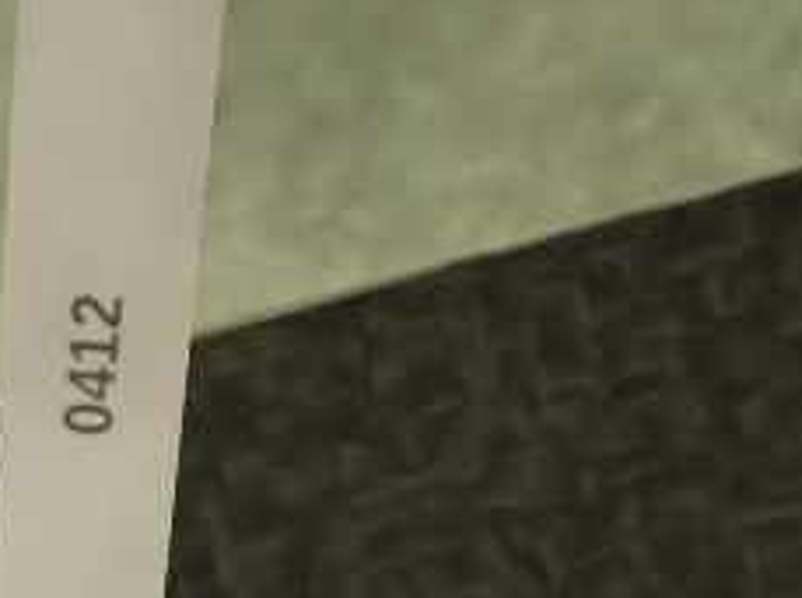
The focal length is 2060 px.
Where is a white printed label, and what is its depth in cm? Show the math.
Position in the image: (85, 515)
Endpoints: (7, 184), (206, 199)
Size in pixels = sqrt((206 - 7)^2 + (199 - 184)^2) = 200 px
Real size: about 1.2 cm
Distance = focal length * real size / size in pixels = 2060 * 1.2 / 200 = 12.4 cm
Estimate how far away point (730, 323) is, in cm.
148.0
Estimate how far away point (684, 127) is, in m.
0.123
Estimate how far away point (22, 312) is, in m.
0.128
